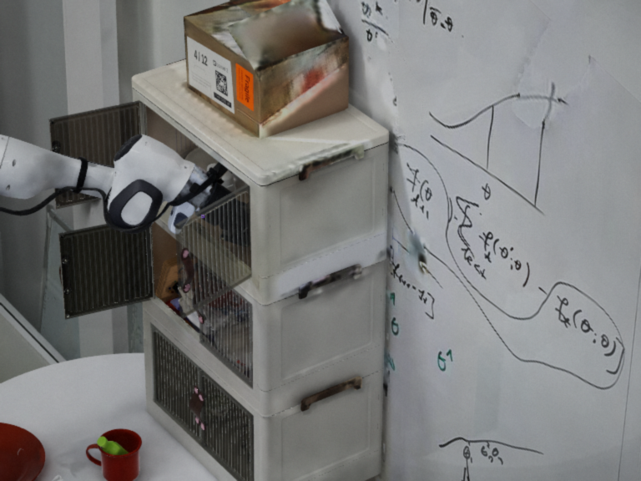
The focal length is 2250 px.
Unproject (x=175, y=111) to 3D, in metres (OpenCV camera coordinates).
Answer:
(-0.278, -0.248, 4.327)

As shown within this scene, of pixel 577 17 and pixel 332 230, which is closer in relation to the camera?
pixel 577 17

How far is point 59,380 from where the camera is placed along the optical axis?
16.325 feet

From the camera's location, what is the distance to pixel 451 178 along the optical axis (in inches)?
163.55

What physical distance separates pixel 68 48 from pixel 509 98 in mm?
1467

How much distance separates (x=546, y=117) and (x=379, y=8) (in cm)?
49.7

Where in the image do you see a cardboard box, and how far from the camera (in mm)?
(290, 73), 4211 mm

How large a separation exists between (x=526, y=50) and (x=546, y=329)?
1.725 ft

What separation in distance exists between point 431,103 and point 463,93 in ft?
0.374

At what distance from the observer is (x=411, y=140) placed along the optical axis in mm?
4234

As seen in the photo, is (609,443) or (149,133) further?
(149,133)

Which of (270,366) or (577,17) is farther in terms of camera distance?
(270,366)

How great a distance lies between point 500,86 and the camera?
3931 millimetres

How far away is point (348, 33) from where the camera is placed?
431.1 cm

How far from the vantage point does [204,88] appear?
4.354m

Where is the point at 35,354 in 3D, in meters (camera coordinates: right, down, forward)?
(-0.734, 0.293, 5.791)

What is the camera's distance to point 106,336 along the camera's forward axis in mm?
5369

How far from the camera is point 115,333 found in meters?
5.339
